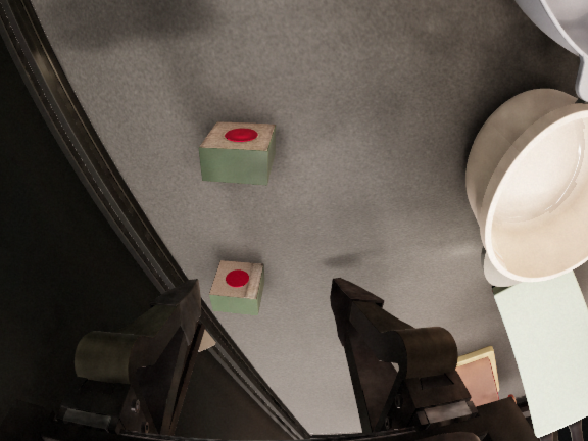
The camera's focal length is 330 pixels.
### What distance separates the cream pot located at x=581, y=155 from the camera? Tell me briefly.
The cream pot located at x=581, y=155 sits about 17.5 centimeters away.

### Camera-to-green block located at x=233, y=155 range? Tell me briefly.
Approximately 16.6 centimeters.

### The surface at x=321, y=354 is how far from the camera? Tell me briefly.
Its depth is about 34.7 centimeters.

### Relative to the camera, is the surface at x=531, y=279 farther off than the surface at x=349, y=7?
Yes

### distance from camera to the surface at x=391, y=70? Tell me briefly.
16.8 centimeters.

### Pick the nearer of the surface at x=417, y=61 and the surface at x=223, y=411. Tell me briefly.
Pretty sure it's the surface at x=417, y=61.

